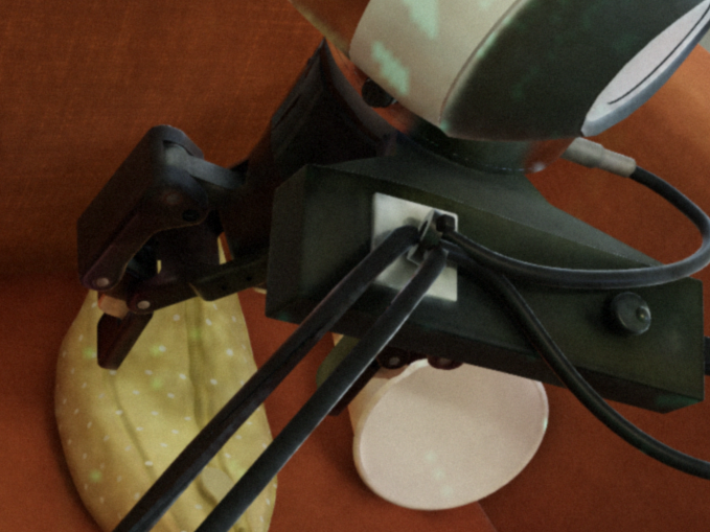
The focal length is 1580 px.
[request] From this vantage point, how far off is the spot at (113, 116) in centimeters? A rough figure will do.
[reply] 65 centimetres
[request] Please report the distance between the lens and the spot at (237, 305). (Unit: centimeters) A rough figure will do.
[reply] 67 centimetres
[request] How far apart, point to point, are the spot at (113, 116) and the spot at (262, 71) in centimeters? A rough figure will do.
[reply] 7 centimetres
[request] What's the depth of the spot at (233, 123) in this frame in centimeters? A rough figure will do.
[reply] 69 centimetres
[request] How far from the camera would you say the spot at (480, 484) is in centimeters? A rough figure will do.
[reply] 72 centimetres
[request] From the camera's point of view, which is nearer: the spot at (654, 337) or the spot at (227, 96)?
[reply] the spot at (654, 337)
